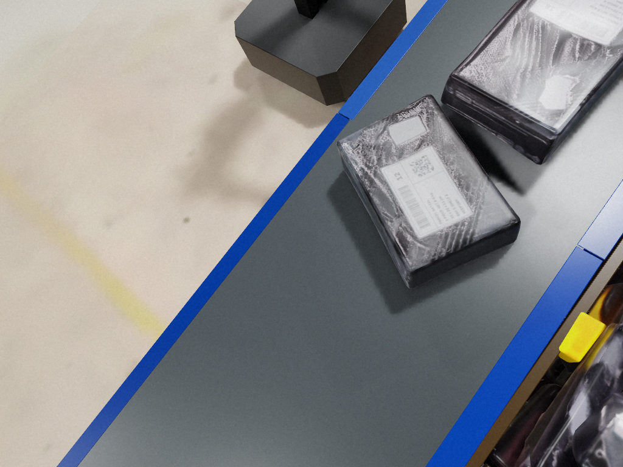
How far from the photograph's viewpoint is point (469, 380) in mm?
782

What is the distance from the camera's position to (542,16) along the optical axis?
833mm

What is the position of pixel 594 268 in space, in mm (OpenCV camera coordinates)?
(486, 60, 789)

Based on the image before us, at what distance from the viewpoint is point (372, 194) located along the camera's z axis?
32.14 inches

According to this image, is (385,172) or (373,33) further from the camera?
(373,33)

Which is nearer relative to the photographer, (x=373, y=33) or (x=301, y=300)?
(x=301, y=300)

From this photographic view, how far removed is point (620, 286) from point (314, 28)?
1.62 m

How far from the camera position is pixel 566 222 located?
825 millimetres

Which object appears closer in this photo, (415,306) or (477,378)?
(477,378)

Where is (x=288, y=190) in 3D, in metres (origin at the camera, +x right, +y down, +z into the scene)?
(-0.051, -0.094, 0.988)

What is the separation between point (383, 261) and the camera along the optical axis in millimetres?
886

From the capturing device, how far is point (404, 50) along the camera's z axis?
1.03 m

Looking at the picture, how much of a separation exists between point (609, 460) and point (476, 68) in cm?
65.1

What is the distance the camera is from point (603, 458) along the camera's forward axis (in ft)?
2.06

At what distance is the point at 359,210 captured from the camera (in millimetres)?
933

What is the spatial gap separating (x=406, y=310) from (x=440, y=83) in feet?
1.61

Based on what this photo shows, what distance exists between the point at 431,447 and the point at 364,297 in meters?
0.28
